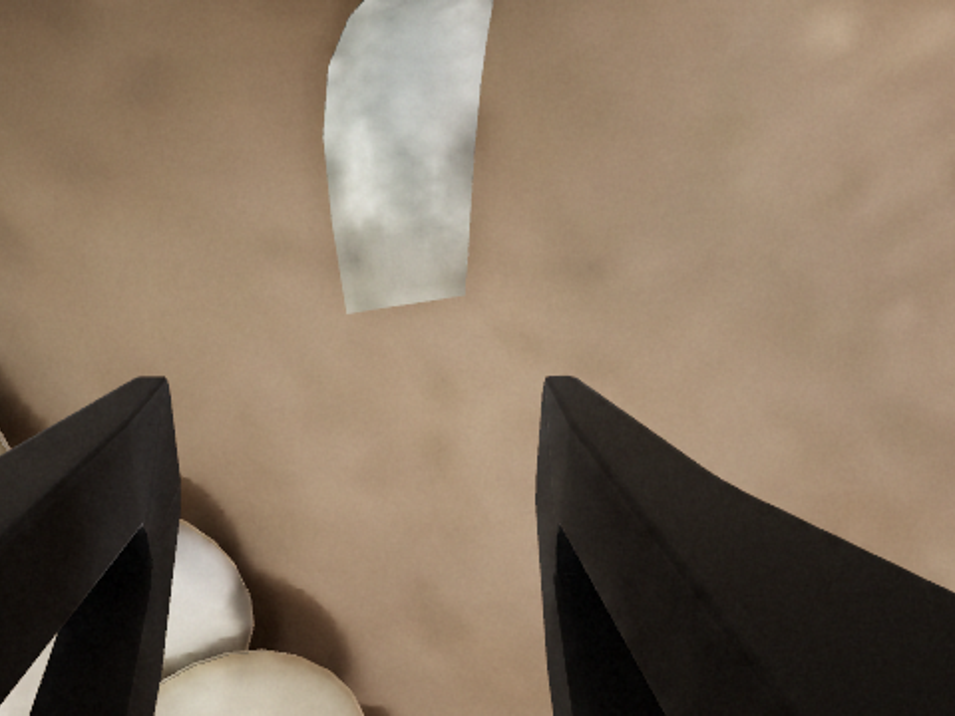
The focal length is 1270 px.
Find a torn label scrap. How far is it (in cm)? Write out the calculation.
Position in the image: (414, 80)
Edges: (324, 147), (473, 162)
Size in the image = √((473 − 324)² + (162 − 147)²) = 150 px
Physical size ≈ 1.9 cm
Depth = focal length × physical size / size in the image = 1270 × 1.9 / 150 = 16.1 cm
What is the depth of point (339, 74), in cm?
15.8
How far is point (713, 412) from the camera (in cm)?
18.8
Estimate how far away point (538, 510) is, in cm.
11.8
